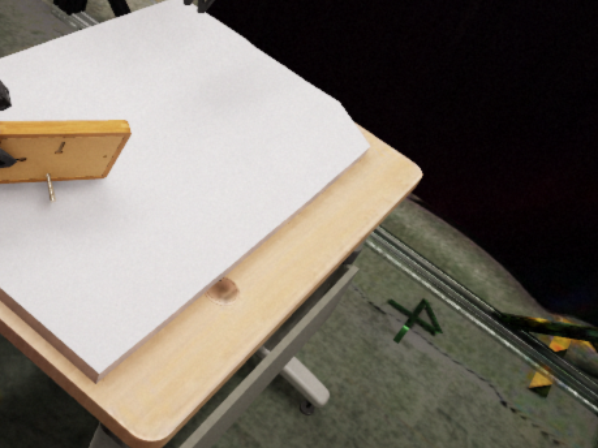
So how far is pixel (x=583, y=268) from pixel (x=589, y=48)? [metres] Roughly is fine. -> 0.7 metres
So how far is pixel (x=541, y=136) from pixel (x=249, y=52)? [metres] Roughly is fine. -> 1.2 metres
So how far is pixel (x=117, y=267) from pixel (x=349, y=76)? [metres] Roughly is fine. -> 1.8 metres
Which of the two, pixel (x=583, y=268) or pixel (x=249, y=52), is further from the camera? -> pixel (x=583, y=268)
